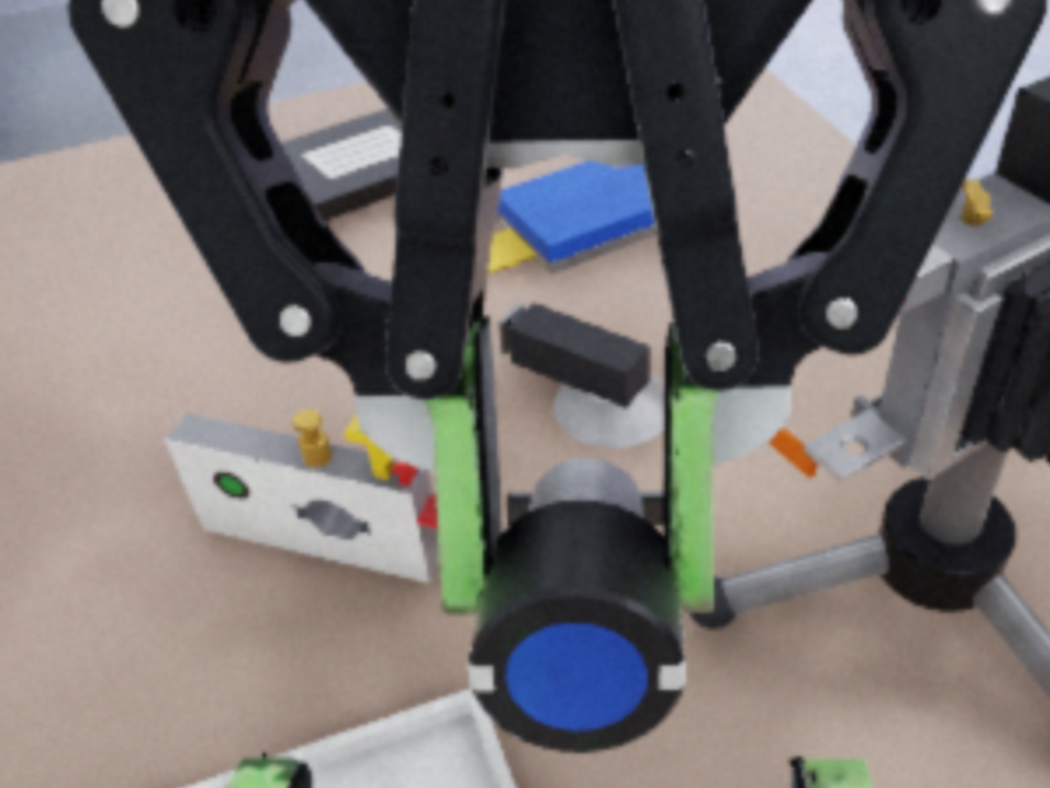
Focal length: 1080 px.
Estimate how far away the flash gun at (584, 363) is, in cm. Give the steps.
Actual size ≈ 4.9 cm
Edges: (562, 426), (599, 326)
Apparent size = √((599 − 562)² + (426 − 326)²) = 107 px
Depth = focal length × actual size ÷ apparent size = 1080 × 4.9 ÷ 107 = 49.5 cm
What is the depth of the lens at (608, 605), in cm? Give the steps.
Actual size ≈ 3.2 cm
Edges: (479, 605), (681, 605)
Apparent size = 681 − 479 = 202 px
Depth = focal length × actual size ÷ apparent size = 1080 × 3.2 ÷ 202 = 17.1 cm
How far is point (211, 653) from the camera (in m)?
0.417
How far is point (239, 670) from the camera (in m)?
0.412
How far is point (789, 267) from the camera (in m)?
0.176
